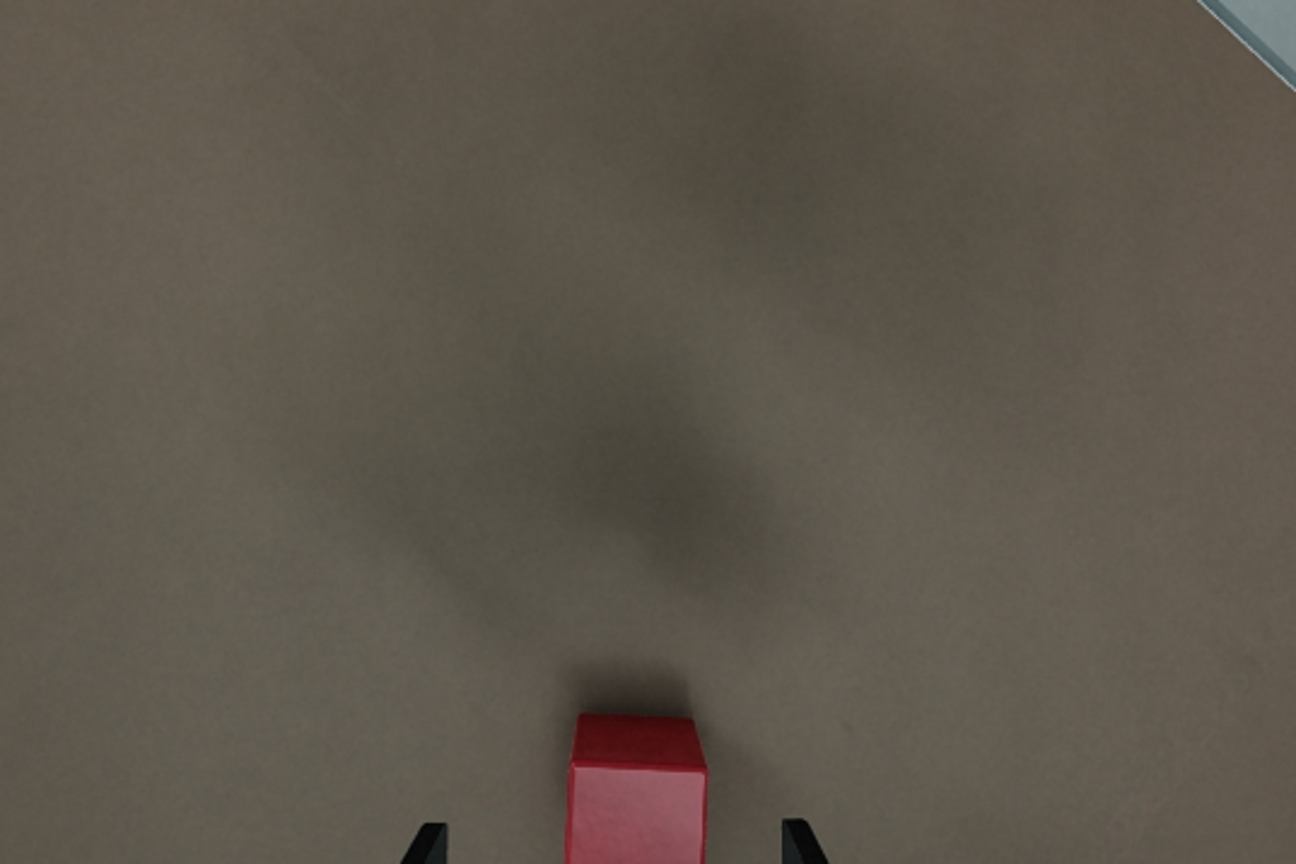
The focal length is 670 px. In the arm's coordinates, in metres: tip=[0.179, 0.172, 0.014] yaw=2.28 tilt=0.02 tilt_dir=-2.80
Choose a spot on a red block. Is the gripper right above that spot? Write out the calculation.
Red block: pixel (655, 833)
Spot straight below the gripper: (617, 702)
Gap right in the picture ≈ 0.013 m
Gap up in the picture ≈ -0.028 m
Picture right, in the arm's axes = (cos(yaw), sin(yaw)) = (cos(2.28), sin(2.28)) = (-0.651, 0.759)
Picture up, in the arm's axes = (-sin(yaw), cos(yaw)) = (-0.759, -0.651)
Move = gap right × picture right + gap up × picture up = 0.013 × (-0.651, 0.759) + (-0.028) × (-0.759, -0.651) = (0.013, 0.028) m
Target = tip + move = (0.179, 0.172) + (0.013, 0.028) = (0.192, 0.200) m
Distance to move = √(0.013² + 0.028²) = 0.031 m
Lined up (within 0.02 m)? 0.031 ≥ 0.02, so no
